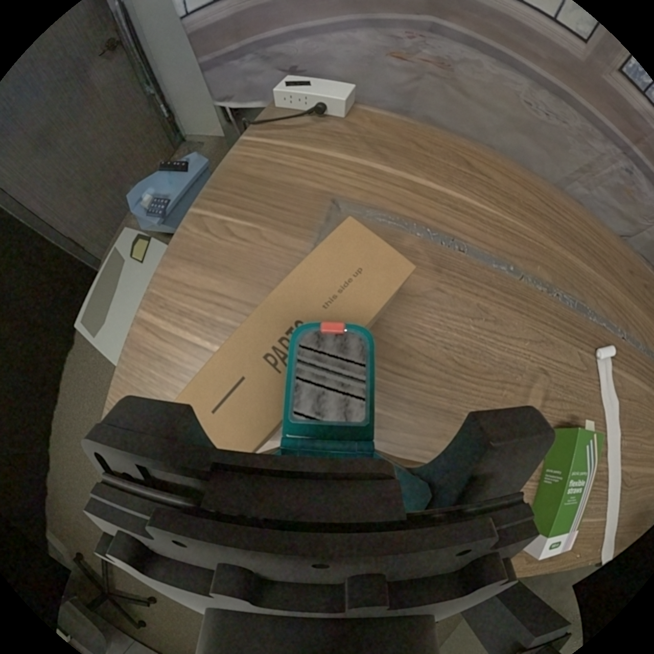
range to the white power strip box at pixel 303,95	38.5 centimeters
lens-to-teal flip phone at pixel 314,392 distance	15.2 centimeters
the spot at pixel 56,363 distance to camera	107.1 centimeters
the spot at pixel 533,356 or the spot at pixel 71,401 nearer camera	The spot at pixel 533,356
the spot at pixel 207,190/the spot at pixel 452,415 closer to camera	The spot at pixel 452,415
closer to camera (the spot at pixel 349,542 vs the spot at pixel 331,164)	The spot at pixel 349,542
